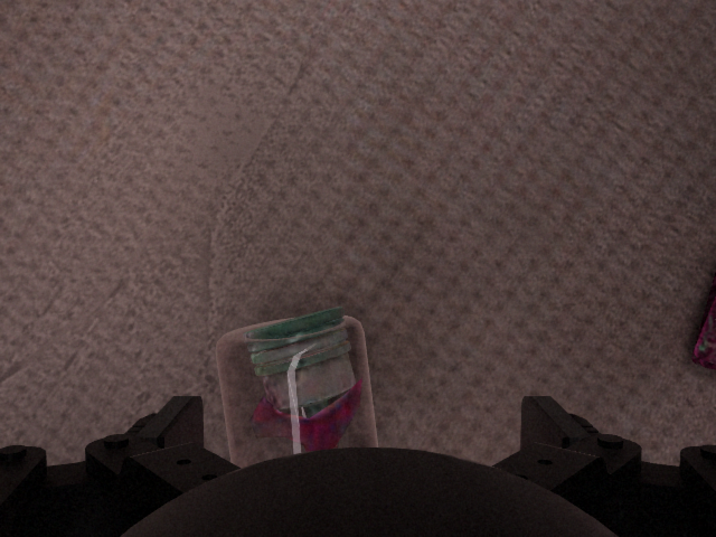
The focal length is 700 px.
Operator: Point 389,435 is the target. How far do I shift sideways and vertically to align in centimeters? Roughly is fine.
Robot: Right by 1 cm, then down by 4 cm.
Operator: Point 574,148 is the target. How far do I shift sideways and vertically to align in centimeters? Roughly is fine.
Robot: Right by 9 cm, then up by 8 cm.
Operator: Left or right: which way must the jaws travel to line up with point 5,389?
Robot: Left.
Operator: Is point 5,389 still farther away than 20 cm along the line the tool tip is pointing? Yes or no?
Robot: No.
Operator: Along the tool's pointing axis, how far past the tip is point 389,435 in centimeters? Roughly is fine.
Robot: 11 cm.
Operator: How far must the end effector move forward until its tips are level with point 574,148 in centimeters? Roughly is fine.
Robot: 11 cm.
